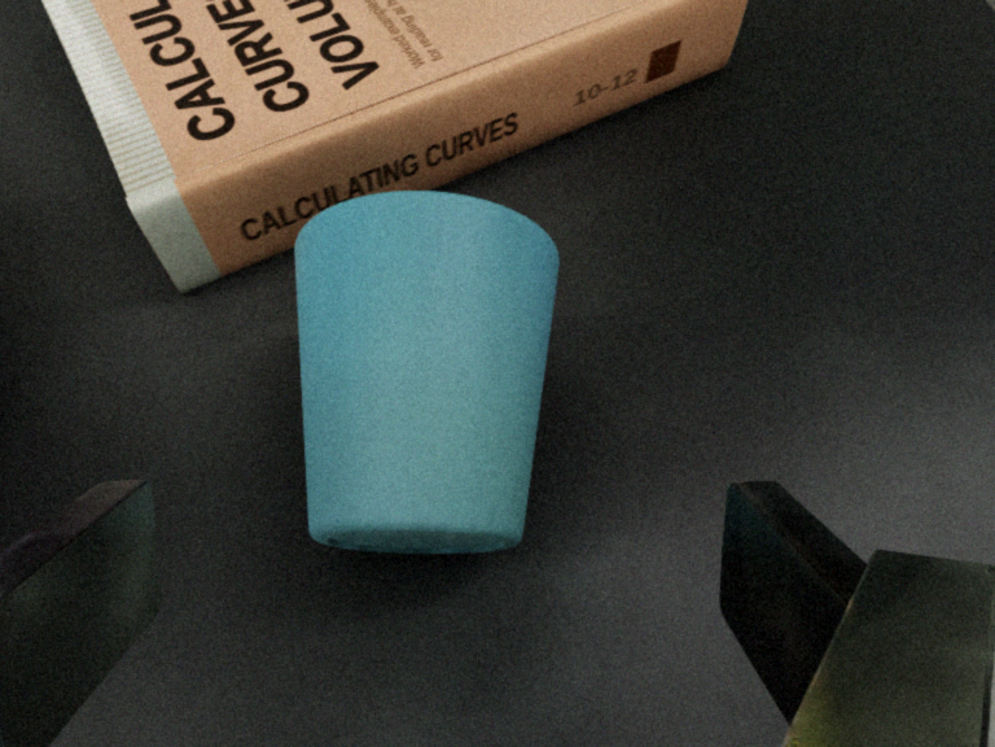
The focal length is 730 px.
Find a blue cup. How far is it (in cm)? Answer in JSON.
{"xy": [402, 440], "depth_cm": 17.0}
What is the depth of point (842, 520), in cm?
22.3
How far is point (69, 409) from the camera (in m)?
0.239
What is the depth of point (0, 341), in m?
0.250
